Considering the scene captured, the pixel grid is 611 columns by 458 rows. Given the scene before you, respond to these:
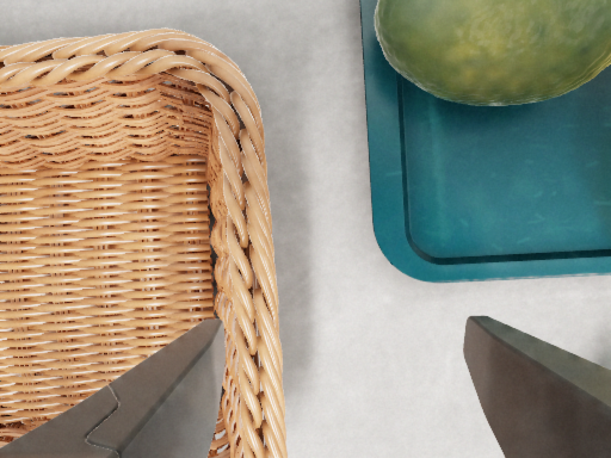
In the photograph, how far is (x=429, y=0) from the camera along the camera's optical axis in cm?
15.2

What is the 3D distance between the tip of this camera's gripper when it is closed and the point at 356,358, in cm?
11.9

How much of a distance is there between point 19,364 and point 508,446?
0.724 ft

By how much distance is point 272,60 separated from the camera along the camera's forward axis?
217 mm

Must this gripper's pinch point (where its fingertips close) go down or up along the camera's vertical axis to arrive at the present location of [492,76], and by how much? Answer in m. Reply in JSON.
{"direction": "up", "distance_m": 0.075}

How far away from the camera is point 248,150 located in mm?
155

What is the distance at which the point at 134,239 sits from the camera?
0.217 meters

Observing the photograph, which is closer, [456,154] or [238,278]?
[238,278]

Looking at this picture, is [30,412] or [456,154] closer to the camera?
[456,154]

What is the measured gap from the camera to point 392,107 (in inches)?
7.96

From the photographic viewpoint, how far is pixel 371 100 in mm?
203

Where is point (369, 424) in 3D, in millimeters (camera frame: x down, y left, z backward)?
(92, -30, -224)

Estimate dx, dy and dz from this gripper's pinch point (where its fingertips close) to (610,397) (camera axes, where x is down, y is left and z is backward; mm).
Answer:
(-1, -34, 42)

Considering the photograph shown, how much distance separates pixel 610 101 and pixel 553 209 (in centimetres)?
4.9

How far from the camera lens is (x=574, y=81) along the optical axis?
0.524 feet

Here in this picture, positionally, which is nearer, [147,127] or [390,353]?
[147,127]

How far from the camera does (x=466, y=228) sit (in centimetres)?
20.7

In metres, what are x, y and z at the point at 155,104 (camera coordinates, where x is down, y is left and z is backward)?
(-0.048, 0.058, -0.184)

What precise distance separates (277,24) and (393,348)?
15.7 cm

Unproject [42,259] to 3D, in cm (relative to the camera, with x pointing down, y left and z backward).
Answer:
(1.4, 12.1, -22.0)

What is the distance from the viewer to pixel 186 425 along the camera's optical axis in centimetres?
7.9

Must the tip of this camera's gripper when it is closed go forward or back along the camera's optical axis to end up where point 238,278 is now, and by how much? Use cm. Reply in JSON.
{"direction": "forward", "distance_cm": 4.6}

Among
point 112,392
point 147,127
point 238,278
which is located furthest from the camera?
point 147,127

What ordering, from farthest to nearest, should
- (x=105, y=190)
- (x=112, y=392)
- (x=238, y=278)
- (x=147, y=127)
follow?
(x=105, y=190), (x=147, y=127), (x=238, y=278), (x=112, y=392)

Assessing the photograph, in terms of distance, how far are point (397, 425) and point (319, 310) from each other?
2.55 inches

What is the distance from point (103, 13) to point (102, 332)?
14.8 centimetres

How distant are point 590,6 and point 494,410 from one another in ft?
0.398
